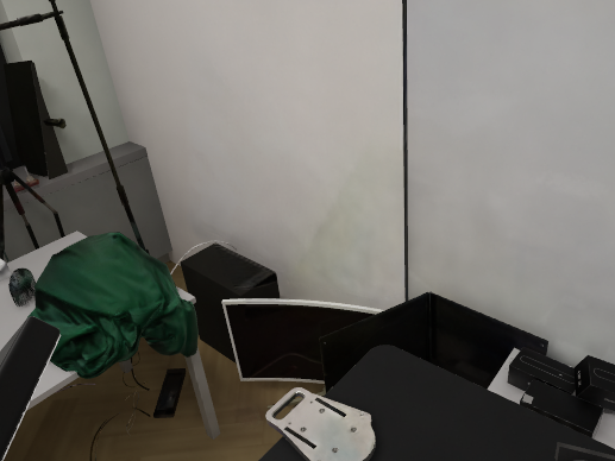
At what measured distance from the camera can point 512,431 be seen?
130.4 centimetres

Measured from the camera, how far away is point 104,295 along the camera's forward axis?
5.906ft

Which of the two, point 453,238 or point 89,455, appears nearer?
point 453,238

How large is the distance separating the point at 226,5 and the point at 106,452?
1.827 metres

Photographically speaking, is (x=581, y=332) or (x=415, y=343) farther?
(x=415, y=343)

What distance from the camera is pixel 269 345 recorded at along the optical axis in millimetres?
2347

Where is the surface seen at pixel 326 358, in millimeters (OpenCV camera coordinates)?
(67, 435, 1909)

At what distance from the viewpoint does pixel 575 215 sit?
1.496 metres

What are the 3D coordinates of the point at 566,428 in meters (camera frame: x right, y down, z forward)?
(0.619, 0.472, 1.292)

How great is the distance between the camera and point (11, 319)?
196.1cm

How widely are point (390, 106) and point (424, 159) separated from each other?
203 millimetres

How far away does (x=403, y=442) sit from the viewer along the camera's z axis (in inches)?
51.86

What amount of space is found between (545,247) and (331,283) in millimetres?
1049

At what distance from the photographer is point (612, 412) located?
5.095 feet

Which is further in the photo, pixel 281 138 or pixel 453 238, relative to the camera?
pixel 281 138

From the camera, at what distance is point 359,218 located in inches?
83.94

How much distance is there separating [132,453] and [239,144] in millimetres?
1344
